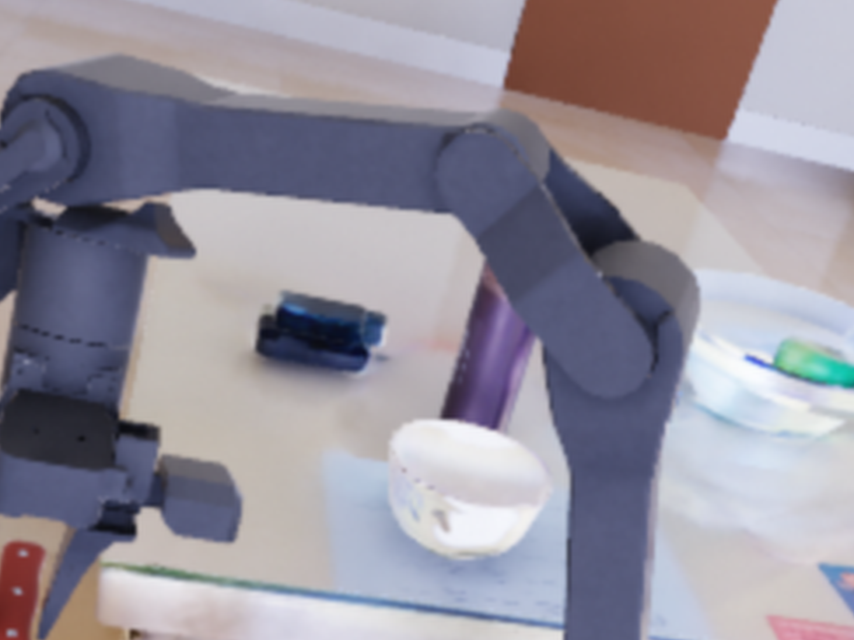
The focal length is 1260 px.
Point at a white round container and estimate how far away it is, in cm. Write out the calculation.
Position in the image: (460, 487)
Edges: (389, 489), (552, 489)
Size in the image = 552 − 389 = 163 px
Actual size ≈ 12.7 cm
Distance from the camera = focal length × actual size / size in the image = 1260 × 12.7 / 163 = 98.2 cm
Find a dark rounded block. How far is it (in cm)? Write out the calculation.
Position in the image: (316, 337)
Edges: (255, 319), (384, 345)
Size in the image = √((384 − 255)² + (345 − 319)²) = 132 px
Actual size ≈ 12.5 cm
Distance from the camera = focal length × actual size / size in the image = 1260 × 12.5 / 132 = 119.3 cm
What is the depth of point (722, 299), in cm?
148.1
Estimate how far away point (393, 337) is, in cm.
130.4
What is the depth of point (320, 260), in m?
1.442
